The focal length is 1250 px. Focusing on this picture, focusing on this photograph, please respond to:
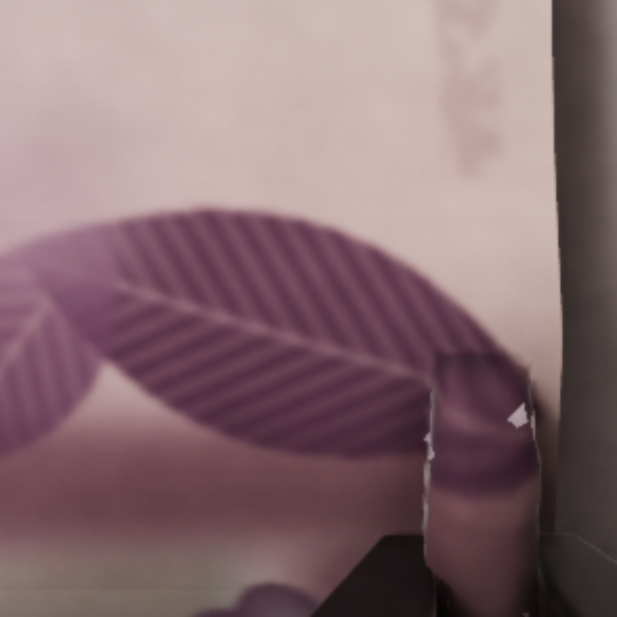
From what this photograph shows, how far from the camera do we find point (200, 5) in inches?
3.86

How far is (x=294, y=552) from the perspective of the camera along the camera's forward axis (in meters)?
0.11

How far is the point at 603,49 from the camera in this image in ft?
0.38

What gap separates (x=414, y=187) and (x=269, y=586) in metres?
0.04

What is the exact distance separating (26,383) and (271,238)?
24 millimetres

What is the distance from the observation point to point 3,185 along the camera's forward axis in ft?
0.33

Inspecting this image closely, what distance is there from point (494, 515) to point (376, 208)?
0.03 metres

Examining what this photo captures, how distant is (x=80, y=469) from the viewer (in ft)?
0.36

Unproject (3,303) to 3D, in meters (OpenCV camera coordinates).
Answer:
(-0.025, 0.000, 0.105)

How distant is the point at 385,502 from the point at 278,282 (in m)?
0.02

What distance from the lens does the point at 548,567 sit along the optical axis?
9.8cm

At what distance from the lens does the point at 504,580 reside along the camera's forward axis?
0.313ft

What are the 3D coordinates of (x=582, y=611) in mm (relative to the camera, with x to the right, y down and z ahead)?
(20, 22, 88)

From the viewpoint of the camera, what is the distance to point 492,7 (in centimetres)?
9.7

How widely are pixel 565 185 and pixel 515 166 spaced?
22mm

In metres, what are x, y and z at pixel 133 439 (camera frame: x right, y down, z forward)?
(-0.015, 0.011, 0.108)

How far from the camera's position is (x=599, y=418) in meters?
0.13
